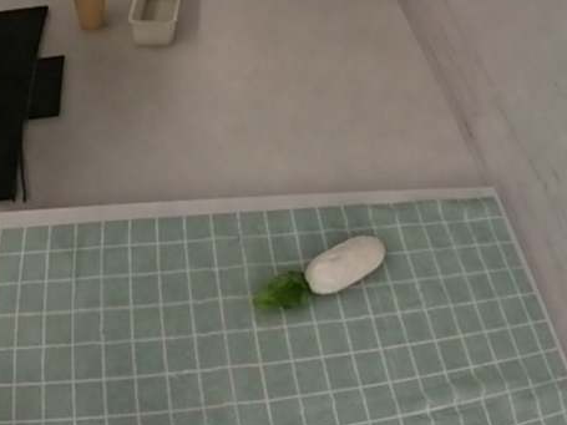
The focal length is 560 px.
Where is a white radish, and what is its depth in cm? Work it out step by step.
Position in the image: (319, 276)
Opposite edges: (259, 307), (383, 244)
Apparent size = √((383 - 259)² + (307 - 244)²) = 139 px
Real size ≈ 18.9 cm
Distance from the camera = focal length · real size / apparent size = 560 · 18.9 / 139 = 76.1 cm
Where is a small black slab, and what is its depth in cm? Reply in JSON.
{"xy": [46, 107], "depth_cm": 84.1}
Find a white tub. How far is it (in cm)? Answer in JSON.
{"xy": [146, 25], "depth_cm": 95.4}
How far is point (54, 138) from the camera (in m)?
0.819
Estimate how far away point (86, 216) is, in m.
0.725
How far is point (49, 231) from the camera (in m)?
0.695
